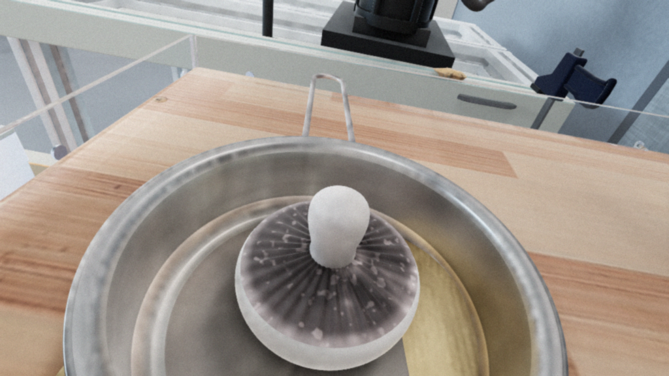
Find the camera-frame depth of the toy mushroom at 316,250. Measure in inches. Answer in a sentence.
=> Measured from the camera, the toy mushroom at 316,250 is 2.9 inches away.
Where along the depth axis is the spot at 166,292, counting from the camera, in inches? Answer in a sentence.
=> In camera coordinates, the spot at 166,292 has a depth of 3.5 inches.
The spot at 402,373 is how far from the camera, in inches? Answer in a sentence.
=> From the lens, the spot at 402,373 is about 3.3 inches away.
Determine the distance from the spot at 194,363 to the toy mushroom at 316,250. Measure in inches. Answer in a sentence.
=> The spot at 194,363 and the toy mushroom at 316,250 are 1.6 inches apart.
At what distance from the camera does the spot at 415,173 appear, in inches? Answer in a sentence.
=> The camera is separated from the spot at 415,173 by 4.2 inches.
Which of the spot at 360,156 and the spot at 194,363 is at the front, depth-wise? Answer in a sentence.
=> In this photo, of the spot at 360,156 and the spot at 194,363, the one closer to the camera is the spot at 194,363.
